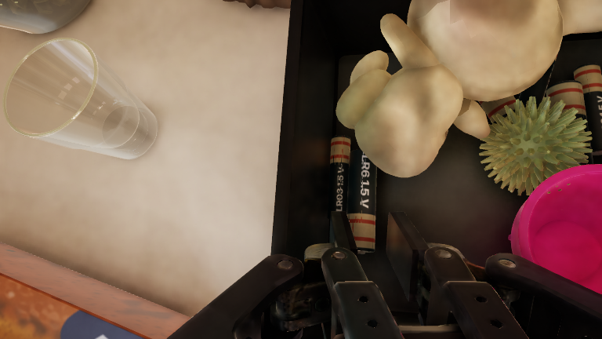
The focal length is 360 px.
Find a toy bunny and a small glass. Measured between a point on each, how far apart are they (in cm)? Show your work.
Toy bunny: at (487, 45), depth ≈ 13.1 cm
Small glass: at (43, 98), depth ≈ 19.3 cm
Offset across the image ≈ 20.4 cm
Depth offset = 19.3 − 13.1 = 6.2 cm
Total distance = √(offset across the image² + depth offset²) = √(20.4² + 6.2²) = 21.3 cm
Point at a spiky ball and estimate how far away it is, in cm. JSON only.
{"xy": [552, 136], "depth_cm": 15.1}
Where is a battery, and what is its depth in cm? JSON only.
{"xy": [339, 178], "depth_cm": 18.2}
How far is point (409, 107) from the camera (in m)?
0.137
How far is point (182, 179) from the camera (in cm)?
21.6
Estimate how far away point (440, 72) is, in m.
0.141
